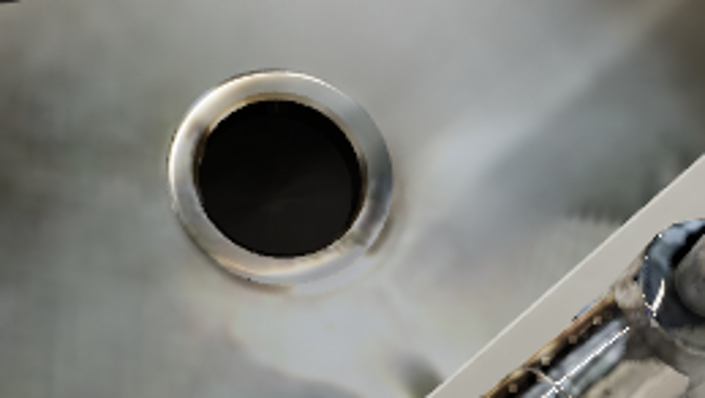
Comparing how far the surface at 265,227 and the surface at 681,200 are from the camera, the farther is the surface at 265,227.
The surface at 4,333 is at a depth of 1057 mm.
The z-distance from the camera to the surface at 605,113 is 1148 mm.
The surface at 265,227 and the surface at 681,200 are 257 mm apart.
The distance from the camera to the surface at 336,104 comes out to 1124 mm.
